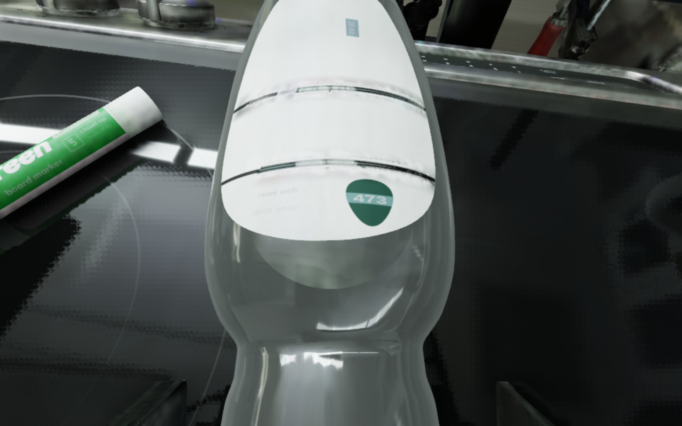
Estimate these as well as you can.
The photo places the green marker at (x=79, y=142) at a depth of fifteen centimetres.
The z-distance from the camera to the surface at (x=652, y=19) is one hundred seven centimetres.
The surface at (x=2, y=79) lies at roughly nineteen centimetres from the camera.
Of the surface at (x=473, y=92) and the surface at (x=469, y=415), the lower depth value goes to the surface at (x=469, y=415).
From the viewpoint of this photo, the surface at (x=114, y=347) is thirteen centimetres away.
